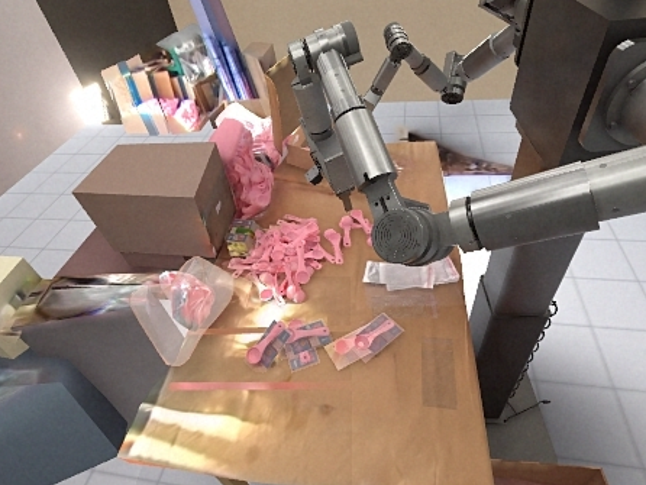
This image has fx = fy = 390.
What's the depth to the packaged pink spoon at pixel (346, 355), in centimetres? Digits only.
87.9
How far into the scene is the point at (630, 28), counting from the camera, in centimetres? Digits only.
52.4
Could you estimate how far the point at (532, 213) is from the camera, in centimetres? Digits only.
44.9
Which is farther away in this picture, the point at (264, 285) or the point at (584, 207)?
point at (264, 285)
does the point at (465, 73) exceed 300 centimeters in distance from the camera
no
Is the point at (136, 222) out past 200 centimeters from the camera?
no
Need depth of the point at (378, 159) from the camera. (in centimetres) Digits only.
51.9
